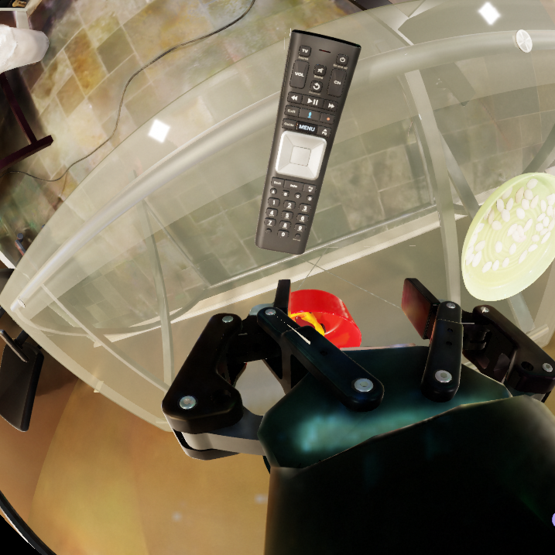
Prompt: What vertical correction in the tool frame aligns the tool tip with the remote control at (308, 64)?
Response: About 5.8 inches up.

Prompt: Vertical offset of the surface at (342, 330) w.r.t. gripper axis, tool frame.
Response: Roughly 4.9 inches down.

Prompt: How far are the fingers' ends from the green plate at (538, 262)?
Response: About 13.2 inches from the green plate at (538, 262).

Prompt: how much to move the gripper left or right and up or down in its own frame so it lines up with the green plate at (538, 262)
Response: Go 12.5 inches right and 0.8 inches down.

